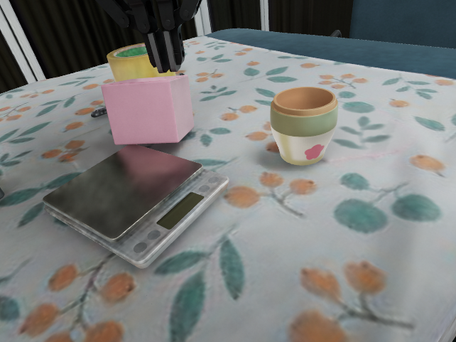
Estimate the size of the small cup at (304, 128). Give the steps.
True size ~ 7.1 cm
Edge pixels: (304, 86), (304, 164)
Apparent size = 164 - 86 = 78 px
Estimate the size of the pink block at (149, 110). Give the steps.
True size ~ 9.0 cm
Edge pixels: (107, 114), (191, 107)
Apparent size = sqrt((191 - 107)**2 + (114 - 107)**2) = 84 px
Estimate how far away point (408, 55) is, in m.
0.48
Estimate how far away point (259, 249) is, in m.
0.20
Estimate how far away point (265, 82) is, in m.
0.46
